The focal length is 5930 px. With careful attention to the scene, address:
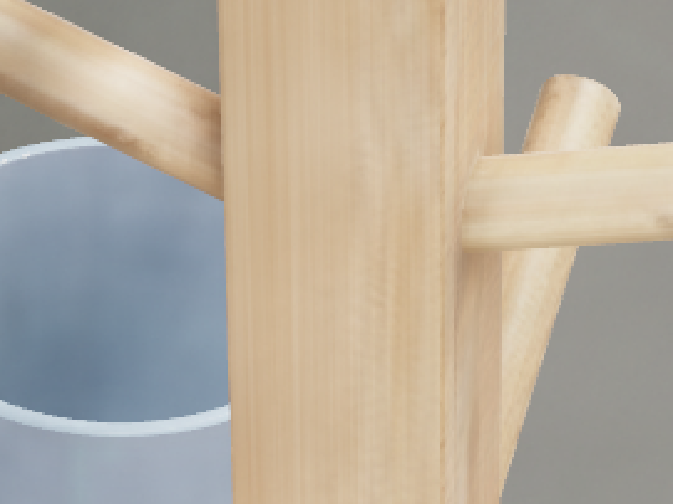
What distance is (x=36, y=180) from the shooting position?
998 mm

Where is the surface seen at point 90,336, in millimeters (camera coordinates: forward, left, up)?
(1021, 42, -15)

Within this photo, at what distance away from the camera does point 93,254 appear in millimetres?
1011

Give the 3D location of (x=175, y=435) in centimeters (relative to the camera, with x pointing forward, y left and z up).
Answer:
(94.2, 2.6, -2.9)

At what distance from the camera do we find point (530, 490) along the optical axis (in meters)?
1.09

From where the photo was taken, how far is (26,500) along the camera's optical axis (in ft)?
3.12

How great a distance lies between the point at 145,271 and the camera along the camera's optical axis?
1013mm

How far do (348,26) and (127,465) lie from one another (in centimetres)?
34.3

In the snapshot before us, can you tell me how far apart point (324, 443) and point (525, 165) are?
0.04 meters

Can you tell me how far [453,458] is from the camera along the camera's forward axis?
0.65m

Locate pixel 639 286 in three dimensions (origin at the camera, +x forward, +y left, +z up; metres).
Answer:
(1.142, -0.058, -0.007)

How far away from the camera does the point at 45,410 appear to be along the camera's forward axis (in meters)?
1.03

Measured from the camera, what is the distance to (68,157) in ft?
3.27

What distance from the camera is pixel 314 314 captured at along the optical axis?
635mm
